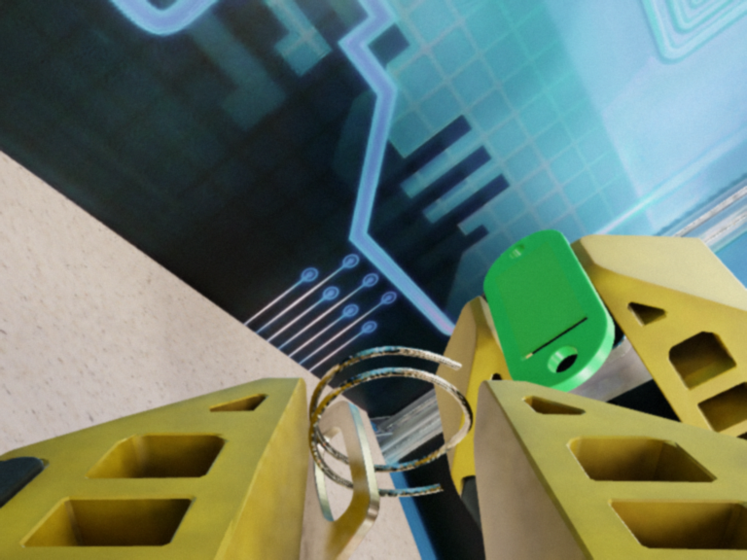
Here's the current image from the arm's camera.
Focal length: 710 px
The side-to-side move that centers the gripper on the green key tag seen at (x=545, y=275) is 3.3 cm right.
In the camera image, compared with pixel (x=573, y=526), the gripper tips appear higher.
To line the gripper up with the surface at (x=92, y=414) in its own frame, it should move 17.2 cm left and 22.3 cm down.
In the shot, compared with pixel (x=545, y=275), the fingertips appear lower.
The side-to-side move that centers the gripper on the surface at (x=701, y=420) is 6.5 cm right.
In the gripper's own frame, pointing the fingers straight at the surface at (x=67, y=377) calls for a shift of 18.8 cm left and 20.4 cm down.
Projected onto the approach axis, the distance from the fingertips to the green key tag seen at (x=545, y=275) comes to 5.2 cm.
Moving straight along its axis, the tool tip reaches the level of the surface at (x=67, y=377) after 27.1 cm.
